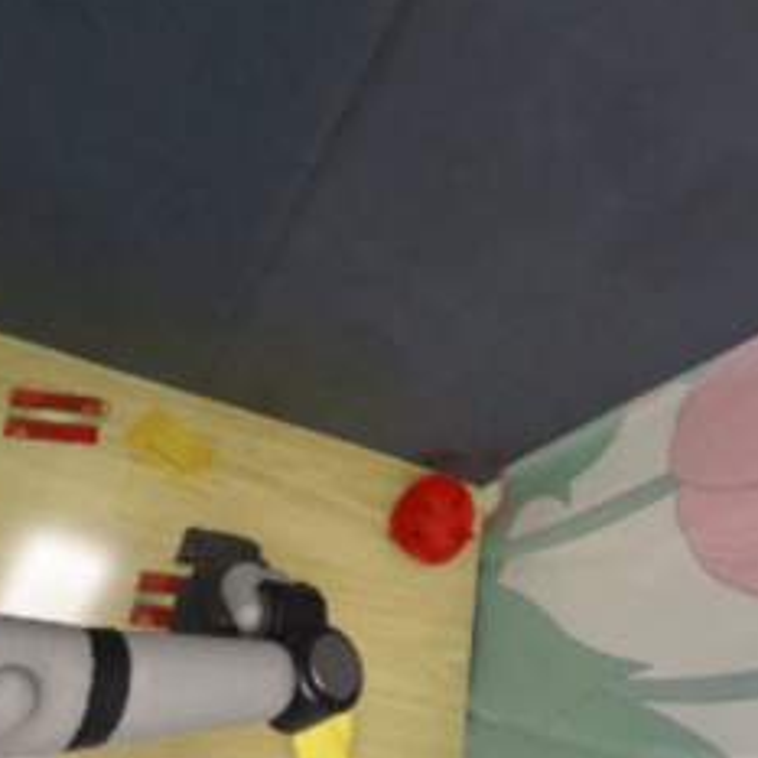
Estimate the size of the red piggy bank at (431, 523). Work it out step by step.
Actual size ≈ 10.9 cm
Edge pixels: (431, 474), (431, 565)
Size in pixels = 565 − 474 = 91 px
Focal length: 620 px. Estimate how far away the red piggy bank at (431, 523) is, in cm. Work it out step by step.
Depth = focal length × actual size ÷ size in pixels = 620 × 10.9 ÷ 91 = 74.3 cm
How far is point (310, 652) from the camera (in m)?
0.439
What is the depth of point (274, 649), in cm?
42.8
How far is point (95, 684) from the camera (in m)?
0.325
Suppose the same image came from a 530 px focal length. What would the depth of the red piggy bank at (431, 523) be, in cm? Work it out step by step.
Depth = focal length × actual size ÷ size in pixels = 530 × 10.9 ÷ 91 = 63.5 cm
